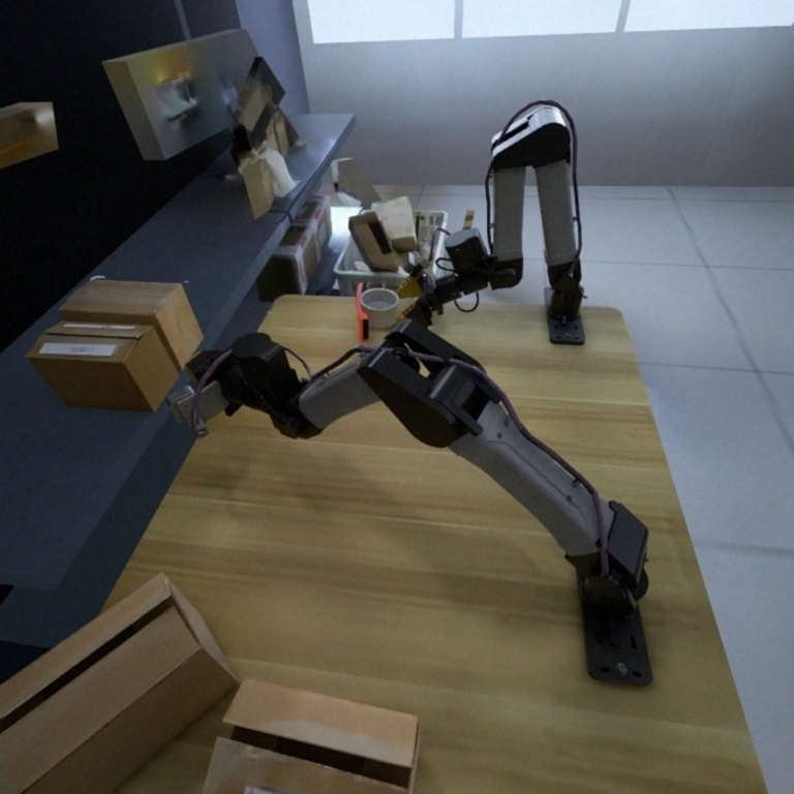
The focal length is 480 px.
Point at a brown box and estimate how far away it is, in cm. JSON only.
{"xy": [98, 357], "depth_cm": 76.5}
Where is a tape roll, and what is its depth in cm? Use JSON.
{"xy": [363, 316], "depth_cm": 98.8}
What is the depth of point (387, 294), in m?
1.078
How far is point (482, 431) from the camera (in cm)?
49.5
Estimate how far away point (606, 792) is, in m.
0.491
